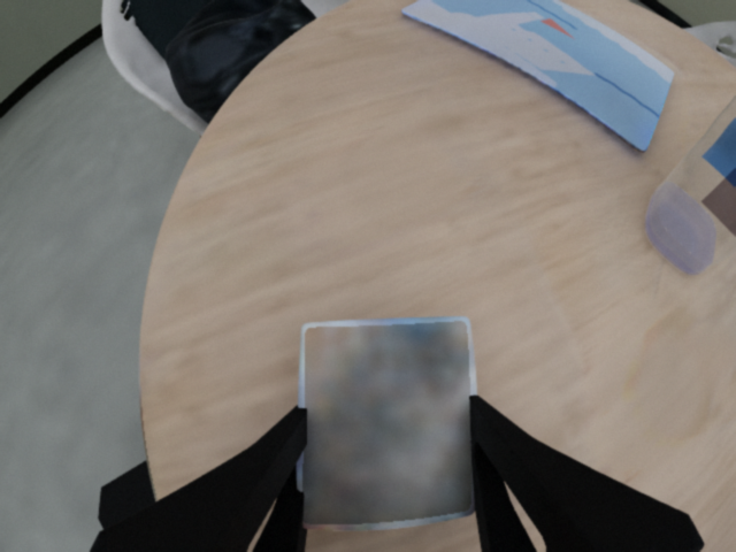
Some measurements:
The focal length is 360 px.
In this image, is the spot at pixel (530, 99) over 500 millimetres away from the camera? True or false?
False.
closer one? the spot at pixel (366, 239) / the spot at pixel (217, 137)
The spot at pixel (366, 239).
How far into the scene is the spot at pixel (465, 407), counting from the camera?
Looks like 100 millimetres.
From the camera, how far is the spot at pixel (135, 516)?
Roughly 40 millimetres from the viewpoint.
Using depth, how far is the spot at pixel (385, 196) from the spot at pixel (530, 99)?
About 147 millimetres, straight-line.
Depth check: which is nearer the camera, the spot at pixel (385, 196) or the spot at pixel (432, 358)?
The spot at pixel (432, 358) is nearer the lens.
